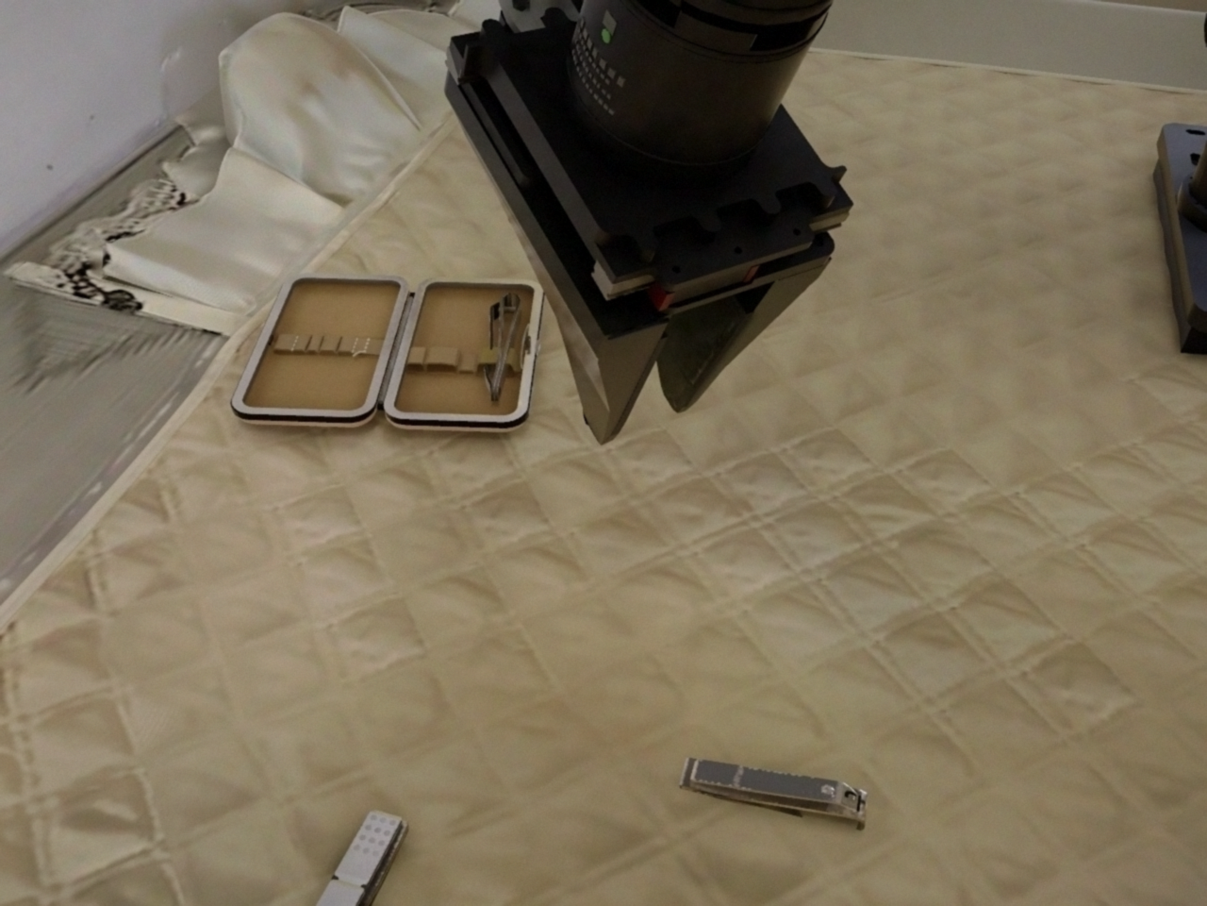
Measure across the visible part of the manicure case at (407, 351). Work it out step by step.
Physical size ≈ 12.5 cm
Edges: (253, 347), (538, 356)
Size in the image = √((538 - 253)² + (356 - 347)²) = 285 px
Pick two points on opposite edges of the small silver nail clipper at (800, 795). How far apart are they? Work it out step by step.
Physical size ≈ 5.6 cm
Edges: (683, 770), (867, 810)
Size in the image = √((867 - 683)² + (810 - 770)²) = 188 px
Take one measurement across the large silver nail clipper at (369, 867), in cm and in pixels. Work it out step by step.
Physical size ≈ 1.4 cm
Edges: (345, 854), (386, 877)
Size in the image = √((386 - 345)² + (877 - 854)²) = 47 px
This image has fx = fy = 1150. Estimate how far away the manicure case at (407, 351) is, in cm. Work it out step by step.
Distance = focal length · physical size / size in the image = 1150 · 12.5 / 285 = 50.4 cm
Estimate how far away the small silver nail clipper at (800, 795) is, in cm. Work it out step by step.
Distance = focal length · physical size / size in the image = 1150 · 5.6 / 188 = 34.3 cm
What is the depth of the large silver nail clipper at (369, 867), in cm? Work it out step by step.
Distance = focal length · physical size / size in the image = 1150 · 1.4 / 47 = 34.3 cm
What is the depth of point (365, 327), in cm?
52.7
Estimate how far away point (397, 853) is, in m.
0.336
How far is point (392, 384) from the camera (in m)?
0.486
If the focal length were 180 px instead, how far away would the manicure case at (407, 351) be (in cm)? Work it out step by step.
Distance = focal length · physical size / size in the image = 180 · 12.5 / 285 = 7.9 cm
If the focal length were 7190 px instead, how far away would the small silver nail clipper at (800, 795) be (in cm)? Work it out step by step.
Distance = focal length · physical size / size in the image = 7190 · 5.6 / 188 = 214.2 cm
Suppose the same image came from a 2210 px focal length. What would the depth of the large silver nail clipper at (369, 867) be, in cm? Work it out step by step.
Distance = focal length · physical size / size in the image = 2210 · 1.4 / 47 = 65.8 cm
